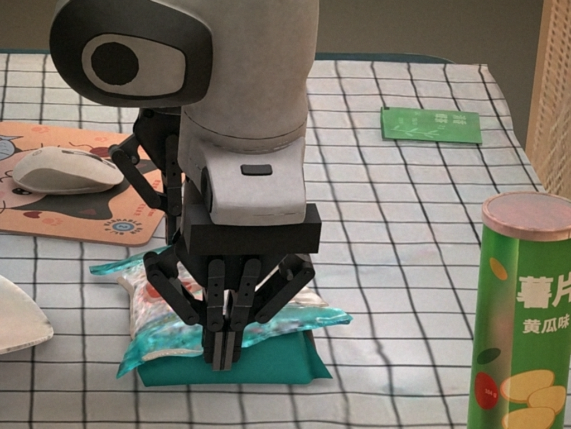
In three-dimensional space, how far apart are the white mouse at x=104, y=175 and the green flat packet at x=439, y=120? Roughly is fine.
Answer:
Approx. 39 cm.
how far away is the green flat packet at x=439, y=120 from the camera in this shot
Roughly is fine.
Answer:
Approx. 225 cm.
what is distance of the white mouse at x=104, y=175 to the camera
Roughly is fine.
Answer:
Approx. 202 cm.
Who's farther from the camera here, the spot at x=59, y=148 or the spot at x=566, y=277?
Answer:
The spot at x=59, y=148.
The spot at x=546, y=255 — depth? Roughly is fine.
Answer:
Approx. 150 cm.
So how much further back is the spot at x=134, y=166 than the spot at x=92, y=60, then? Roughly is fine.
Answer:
Approx. 33 cm.
